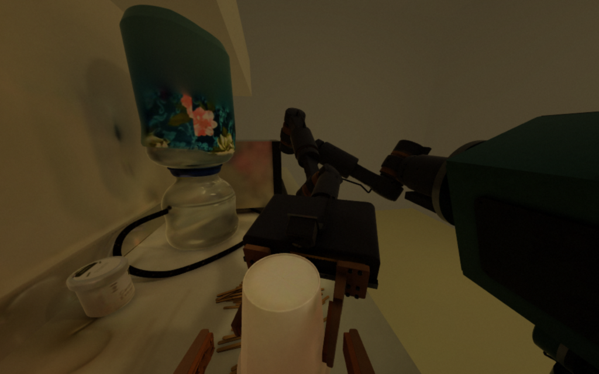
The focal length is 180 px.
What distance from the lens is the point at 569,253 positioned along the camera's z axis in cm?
18.4

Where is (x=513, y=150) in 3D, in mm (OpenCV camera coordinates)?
(272, -47, 233)

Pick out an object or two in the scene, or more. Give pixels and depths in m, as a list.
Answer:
- black braided hose [176,272]: 0.487 m
- clear jar [193,218]: 0.571 m
- teal floral bottle [181,128]: 0.493 m

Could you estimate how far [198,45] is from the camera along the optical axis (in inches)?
18.64

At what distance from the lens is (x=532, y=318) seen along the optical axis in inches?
10.12

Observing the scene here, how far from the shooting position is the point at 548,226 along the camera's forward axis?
19.1cm

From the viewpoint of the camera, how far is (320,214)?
0.22 meters

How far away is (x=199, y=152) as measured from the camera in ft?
1.72

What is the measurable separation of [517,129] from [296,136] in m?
0.39

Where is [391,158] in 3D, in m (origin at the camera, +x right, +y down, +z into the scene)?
(0.260, -0.082, 0.520)

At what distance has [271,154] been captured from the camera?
33.11 inches

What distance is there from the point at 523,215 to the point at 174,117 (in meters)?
0.68

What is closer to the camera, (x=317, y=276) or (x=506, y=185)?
(x=317, y=276)

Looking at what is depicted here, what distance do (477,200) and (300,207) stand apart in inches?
9.65

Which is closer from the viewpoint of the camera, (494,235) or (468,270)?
(494,235)

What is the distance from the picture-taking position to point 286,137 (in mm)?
605

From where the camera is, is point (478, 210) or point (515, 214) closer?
point (515, 214)

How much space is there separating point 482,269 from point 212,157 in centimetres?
65.6
